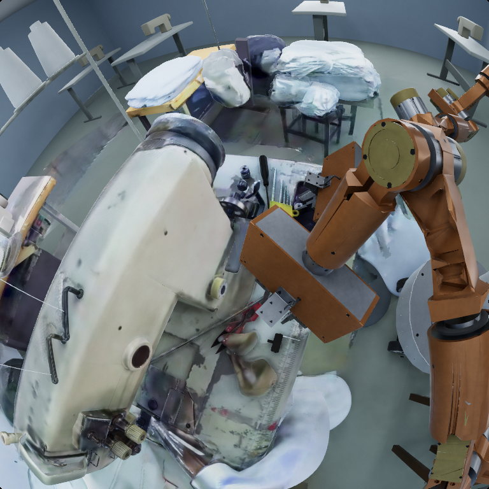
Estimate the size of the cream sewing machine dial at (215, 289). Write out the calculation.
Physical span: about 3.6 cm
Edge pixels: (213, 298), (219, 277)
Span in the image = sqrt((219 - 213)^2 + (298 - 277)^2) = 22 px
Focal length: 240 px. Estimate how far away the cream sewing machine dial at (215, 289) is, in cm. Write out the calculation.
Depth = focal length * physical span / span in the image = 240 * 3.6 / 22 = 39.3 cm
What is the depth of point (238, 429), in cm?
32.3
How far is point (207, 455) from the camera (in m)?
0.28
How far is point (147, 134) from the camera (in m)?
0.30
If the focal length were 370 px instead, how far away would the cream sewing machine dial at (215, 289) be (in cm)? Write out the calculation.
Depth = focal length * physical span / span in the image = 370 * 3.6 / 22 = 60.5 cm
